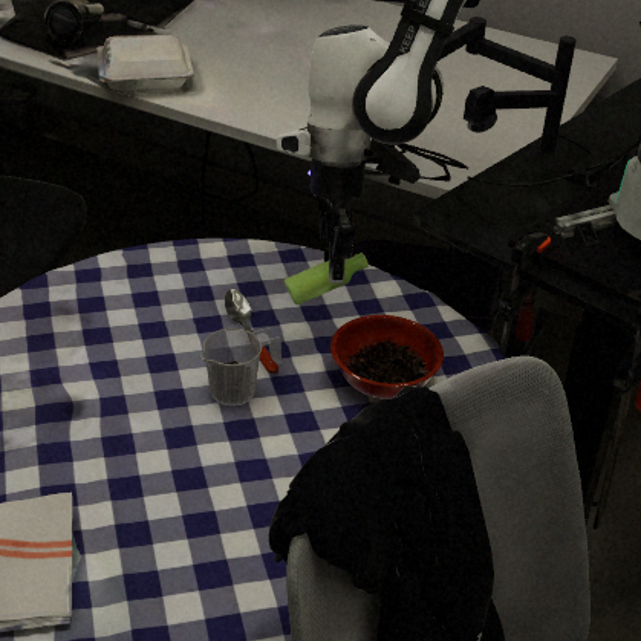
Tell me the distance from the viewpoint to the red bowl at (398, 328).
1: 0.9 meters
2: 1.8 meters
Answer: 2
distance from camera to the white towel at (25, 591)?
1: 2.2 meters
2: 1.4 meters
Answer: 2
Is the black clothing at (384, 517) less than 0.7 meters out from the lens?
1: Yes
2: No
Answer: 2
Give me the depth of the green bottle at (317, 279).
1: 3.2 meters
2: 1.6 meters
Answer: 2
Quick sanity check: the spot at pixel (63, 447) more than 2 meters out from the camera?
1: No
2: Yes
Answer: 1
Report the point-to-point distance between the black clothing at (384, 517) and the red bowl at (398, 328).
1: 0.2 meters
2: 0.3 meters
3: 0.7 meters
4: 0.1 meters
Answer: 3
